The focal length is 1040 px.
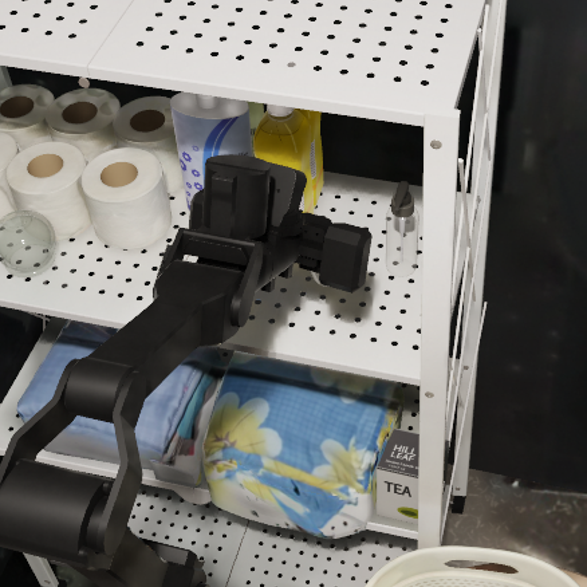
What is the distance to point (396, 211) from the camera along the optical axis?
48.10 inches

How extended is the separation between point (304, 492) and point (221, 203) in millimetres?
650

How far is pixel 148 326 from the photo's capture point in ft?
2.563

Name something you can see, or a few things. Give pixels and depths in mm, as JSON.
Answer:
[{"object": "clear round container", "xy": [24, 245], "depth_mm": 1295}, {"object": "pump bottle", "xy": [401, 224], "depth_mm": 1228}, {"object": "paper roll", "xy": [121, 186], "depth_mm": 1310}]

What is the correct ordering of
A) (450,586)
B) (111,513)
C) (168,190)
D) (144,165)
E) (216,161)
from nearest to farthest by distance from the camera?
1. (111,513)
2. (216,161)
3. (450,586)
4. (144,165)
5. (168,190)

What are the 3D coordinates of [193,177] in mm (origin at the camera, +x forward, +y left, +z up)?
(1328, 127, 148)

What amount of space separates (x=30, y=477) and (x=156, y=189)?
0.685m

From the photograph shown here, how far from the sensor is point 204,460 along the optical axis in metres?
1.475

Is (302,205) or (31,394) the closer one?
(302,205)

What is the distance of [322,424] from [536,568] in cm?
38.3

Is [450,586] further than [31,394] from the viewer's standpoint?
No

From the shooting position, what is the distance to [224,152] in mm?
1278

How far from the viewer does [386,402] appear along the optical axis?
59.57 inches

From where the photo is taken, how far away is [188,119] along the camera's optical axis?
1.251 meters

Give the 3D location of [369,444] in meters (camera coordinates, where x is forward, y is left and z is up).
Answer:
(1.472, -0.107, -0.212)

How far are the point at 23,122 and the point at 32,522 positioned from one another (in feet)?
2.803

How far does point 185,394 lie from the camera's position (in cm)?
150.8

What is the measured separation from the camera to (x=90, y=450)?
1.543m
